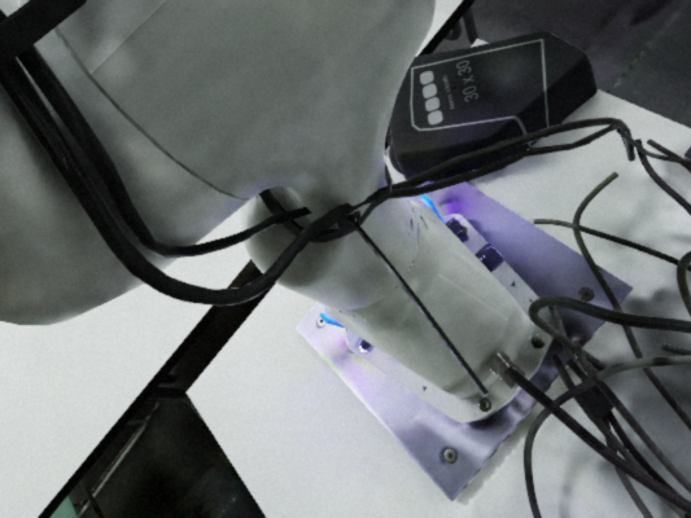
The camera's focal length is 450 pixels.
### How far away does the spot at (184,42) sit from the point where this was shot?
5.7 inches, roughly.

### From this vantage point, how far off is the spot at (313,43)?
I'd say 5.9 inches.

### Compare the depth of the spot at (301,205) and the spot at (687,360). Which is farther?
It would be the spot at (687,360).

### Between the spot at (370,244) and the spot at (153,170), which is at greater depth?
The spot at (370,244) is more distant.

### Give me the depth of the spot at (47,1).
Depth: 4.7 inches.

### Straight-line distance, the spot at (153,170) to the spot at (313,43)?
2.8 inches

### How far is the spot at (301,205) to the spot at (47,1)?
Estimated: 5.5 inches.

